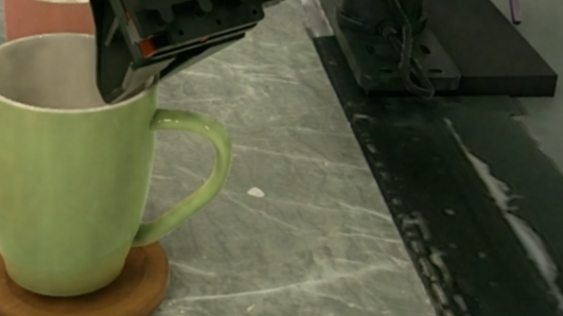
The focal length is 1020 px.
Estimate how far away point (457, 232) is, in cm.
55.4
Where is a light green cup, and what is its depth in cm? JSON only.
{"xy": [42, 205], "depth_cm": 44.0}
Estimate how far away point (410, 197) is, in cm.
58.5
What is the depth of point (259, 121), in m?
0.667
